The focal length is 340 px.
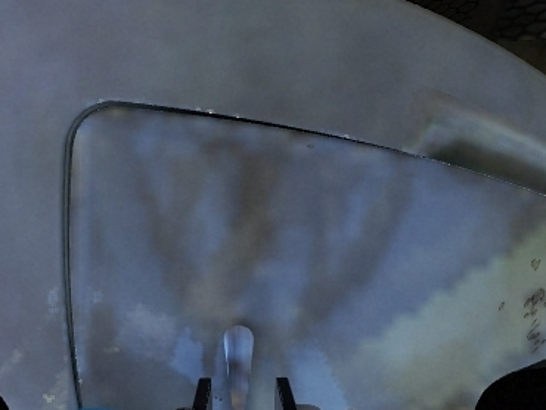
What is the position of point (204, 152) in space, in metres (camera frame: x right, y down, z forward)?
(-0.030, -0.023, 0.144)

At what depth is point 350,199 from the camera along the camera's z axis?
15.9cm

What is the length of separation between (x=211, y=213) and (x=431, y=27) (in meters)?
0.147

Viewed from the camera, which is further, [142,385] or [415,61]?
[142,385]

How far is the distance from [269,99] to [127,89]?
0.207 feet

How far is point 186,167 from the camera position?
0.145 metres

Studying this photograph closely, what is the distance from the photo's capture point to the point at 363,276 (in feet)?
0.554

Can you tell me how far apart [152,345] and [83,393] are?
0.249 feet

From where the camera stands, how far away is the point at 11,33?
113mm

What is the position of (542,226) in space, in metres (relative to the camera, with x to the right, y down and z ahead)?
(0.195, 0.015, 0.190)

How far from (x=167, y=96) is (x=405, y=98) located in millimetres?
113

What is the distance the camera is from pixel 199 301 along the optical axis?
0.525 ft

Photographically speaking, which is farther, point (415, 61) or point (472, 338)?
point (472, 338)

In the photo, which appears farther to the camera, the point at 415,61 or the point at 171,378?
the point at 171,378

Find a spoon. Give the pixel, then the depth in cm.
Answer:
(239,336), 16.4 cm

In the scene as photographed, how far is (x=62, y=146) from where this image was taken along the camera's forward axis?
13.4 cm

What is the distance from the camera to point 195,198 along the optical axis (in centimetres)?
14.8

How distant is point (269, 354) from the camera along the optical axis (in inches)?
6.78
